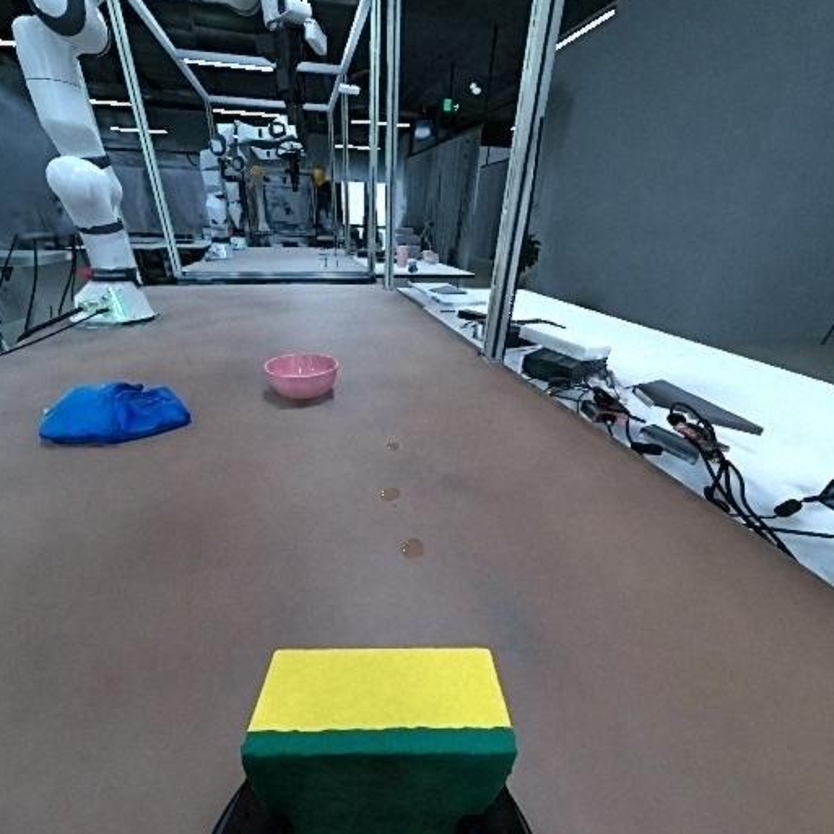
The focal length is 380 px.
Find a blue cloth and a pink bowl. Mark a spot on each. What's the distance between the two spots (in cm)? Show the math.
Blue cloth: at (112, 405), depth ≈ 56.1 cm
Pink bowl: at (316, 379), depth ≈ 66.4 cm
Difference across the image ≈ 28.9 cm
Depth difference = 66.4 - 56.1 = 10.3 cm
Straight-line distance = √(difference across the image² + depth difference²) = √(28.9² + 10.3²) = 30.7 cm
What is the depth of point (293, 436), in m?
0.587
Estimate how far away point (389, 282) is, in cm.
184.3
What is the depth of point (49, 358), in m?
0.868
